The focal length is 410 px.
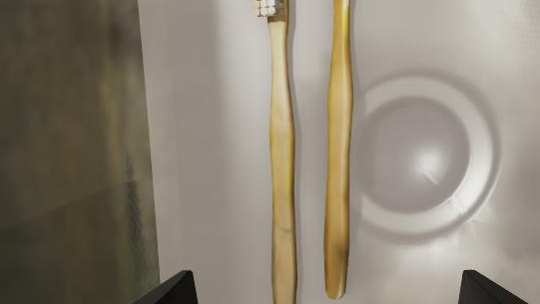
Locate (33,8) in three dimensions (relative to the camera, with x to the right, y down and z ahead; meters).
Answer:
(-0.086, -0.052, 0.161)

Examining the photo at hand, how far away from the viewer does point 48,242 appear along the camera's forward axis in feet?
0.552

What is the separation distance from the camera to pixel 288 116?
201 mm

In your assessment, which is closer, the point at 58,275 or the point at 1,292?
the point at 1,292

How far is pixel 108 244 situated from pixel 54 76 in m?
0.080

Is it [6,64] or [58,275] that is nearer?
[6,64]

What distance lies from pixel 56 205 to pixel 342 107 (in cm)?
12.8

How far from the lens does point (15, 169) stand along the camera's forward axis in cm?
15.4

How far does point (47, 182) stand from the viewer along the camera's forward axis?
0.168m

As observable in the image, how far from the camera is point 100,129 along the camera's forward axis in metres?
0.198

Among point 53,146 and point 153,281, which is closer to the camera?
point 53,146

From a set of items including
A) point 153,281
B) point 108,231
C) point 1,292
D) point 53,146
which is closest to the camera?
point 1,292

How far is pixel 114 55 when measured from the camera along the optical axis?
20.5cm

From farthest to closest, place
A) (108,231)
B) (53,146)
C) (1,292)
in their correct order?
(108,231) > (53,146) > (1,292)

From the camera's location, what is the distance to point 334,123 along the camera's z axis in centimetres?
20.0

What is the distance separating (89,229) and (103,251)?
15mm

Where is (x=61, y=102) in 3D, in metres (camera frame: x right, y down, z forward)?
(-0.082, -0.020, 0.174)

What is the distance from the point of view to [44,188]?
16.6 cm

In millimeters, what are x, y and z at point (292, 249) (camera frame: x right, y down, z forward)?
(12, 49, 211)

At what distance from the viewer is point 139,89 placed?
0.700 ft

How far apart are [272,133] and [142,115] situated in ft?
0.218

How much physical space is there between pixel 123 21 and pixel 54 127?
6.5 cm

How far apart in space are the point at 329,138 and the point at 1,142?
5.16 inches
